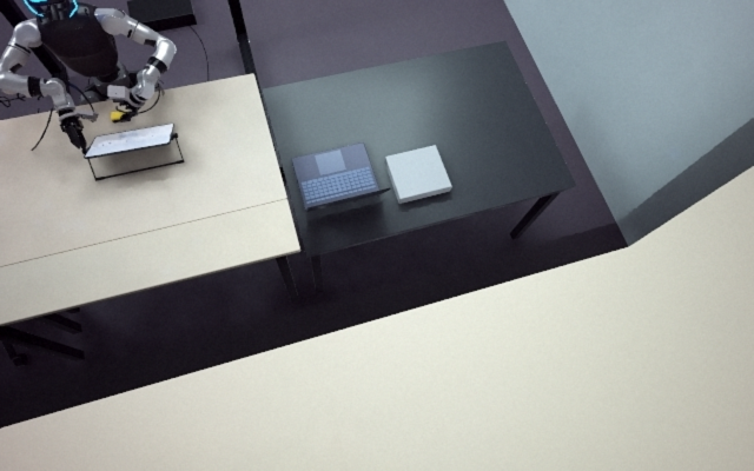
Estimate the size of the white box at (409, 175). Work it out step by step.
Actual span ≈ 22.4 cm
Opposite edges: (391, 180), (444, 167)
Apparent span = √((444 - 391)² + (180 - 167)²) = 55 px
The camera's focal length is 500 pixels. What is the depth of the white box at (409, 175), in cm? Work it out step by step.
Distance from the camera = focal length × actual span / apparent span = 500 × 22.4 / 55 = 203.6 cm
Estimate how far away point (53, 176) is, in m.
1.82
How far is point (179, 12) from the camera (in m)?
3.00
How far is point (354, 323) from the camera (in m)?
2.48
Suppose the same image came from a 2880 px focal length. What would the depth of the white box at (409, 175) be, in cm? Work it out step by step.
Distance from the camera = focal length × actual span / apparent span = 2880 × 22.4 / 55 = 1172.9 cm
